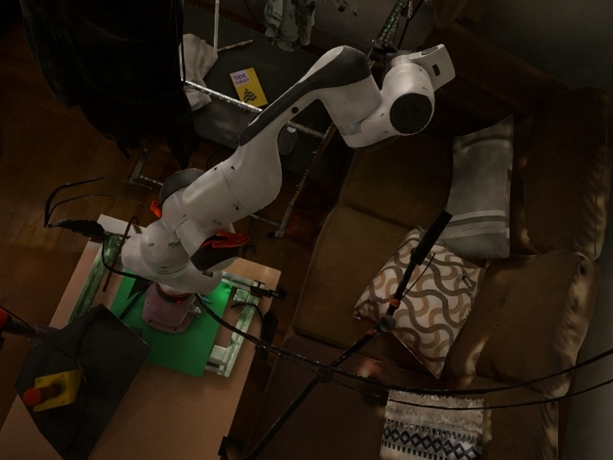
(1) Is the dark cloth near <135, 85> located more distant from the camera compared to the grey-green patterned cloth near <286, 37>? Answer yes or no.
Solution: yes
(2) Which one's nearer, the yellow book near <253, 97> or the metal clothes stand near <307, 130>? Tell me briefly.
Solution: The metal clothes stand is nearer the lens.
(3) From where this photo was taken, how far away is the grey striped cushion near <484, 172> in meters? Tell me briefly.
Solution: It's 2.16 metres away.
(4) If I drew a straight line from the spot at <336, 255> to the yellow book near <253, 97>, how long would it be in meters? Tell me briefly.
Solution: About 0.75 metres.
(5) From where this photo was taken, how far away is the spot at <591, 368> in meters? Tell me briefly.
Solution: Looks like 2.01 metres.
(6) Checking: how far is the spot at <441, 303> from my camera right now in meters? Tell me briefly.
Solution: It's 1.92 metres away.
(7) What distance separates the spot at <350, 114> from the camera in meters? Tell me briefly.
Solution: Looks like 0.89 metres.
